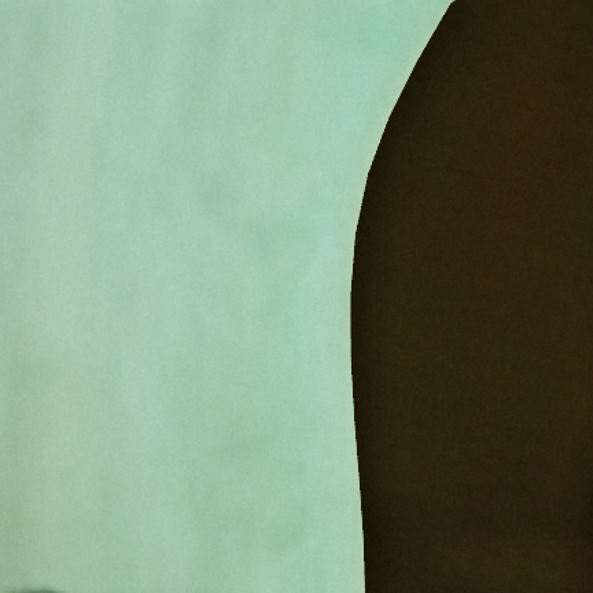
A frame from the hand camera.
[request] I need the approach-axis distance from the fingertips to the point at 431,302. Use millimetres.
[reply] 41 mm
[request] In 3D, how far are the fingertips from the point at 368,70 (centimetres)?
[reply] 3.2 cm
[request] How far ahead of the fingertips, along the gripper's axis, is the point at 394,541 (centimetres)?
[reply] 3.4 cm
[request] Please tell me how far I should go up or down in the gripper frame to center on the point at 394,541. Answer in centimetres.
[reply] 1.9 cm down
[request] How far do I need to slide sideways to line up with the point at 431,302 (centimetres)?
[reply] 1.9 cm to the right
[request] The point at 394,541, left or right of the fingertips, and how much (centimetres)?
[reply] 1.6 cm to the right
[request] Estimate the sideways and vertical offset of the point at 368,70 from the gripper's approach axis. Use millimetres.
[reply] 12 mm to the right / 28 mm up
